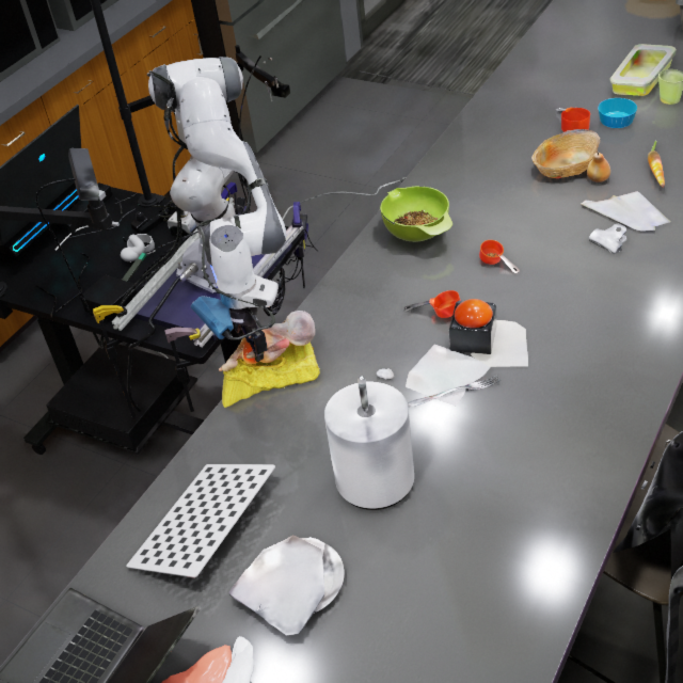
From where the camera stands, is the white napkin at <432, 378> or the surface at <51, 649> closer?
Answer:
surface at <51, 649>
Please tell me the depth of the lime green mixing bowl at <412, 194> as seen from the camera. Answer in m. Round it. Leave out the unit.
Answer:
2.9
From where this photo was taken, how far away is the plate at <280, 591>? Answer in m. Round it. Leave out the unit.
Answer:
2.0
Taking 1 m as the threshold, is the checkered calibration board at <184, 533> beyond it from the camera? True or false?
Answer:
true
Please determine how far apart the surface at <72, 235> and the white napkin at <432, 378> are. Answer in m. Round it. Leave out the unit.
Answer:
1.4
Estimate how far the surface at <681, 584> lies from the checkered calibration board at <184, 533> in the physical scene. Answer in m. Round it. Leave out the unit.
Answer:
1.0
